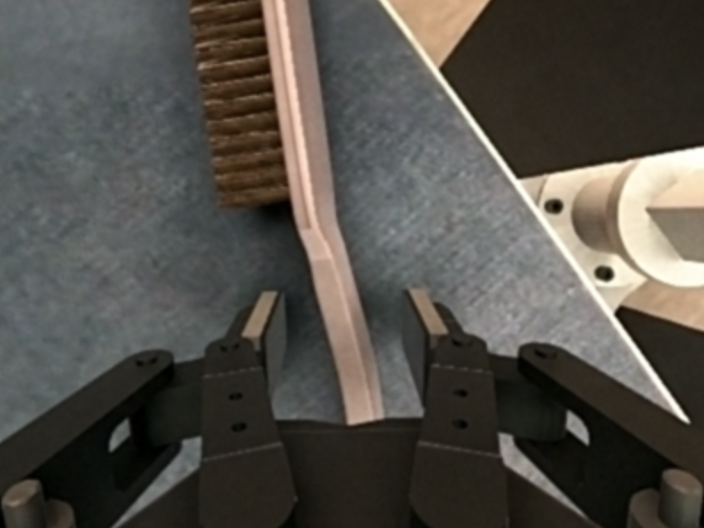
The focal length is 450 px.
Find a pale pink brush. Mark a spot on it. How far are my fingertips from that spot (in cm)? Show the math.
Where the fingertips would meet: pixel (343, 324), depth ~ 15.3 cm
Pale pink brush: pixel (260, 79), depth ~ 13.2 cm
Forward = object depth - fingertip depth = 13.2 - 15.3 = -2.1 cm
Right of the fingertips ~ -2.5 cm
Down from the fingertips ~ -7.6 cm
Total distance = sqrt(forward**2 + right**2 + down**2) = sqrt((-2.1)**2 + (-2.5)**2 + (-7.6)**2) = 8.3 cm
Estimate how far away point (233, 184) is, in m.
0.136
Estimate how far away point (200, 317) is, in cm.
16.5
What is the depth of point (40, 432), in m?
0.082
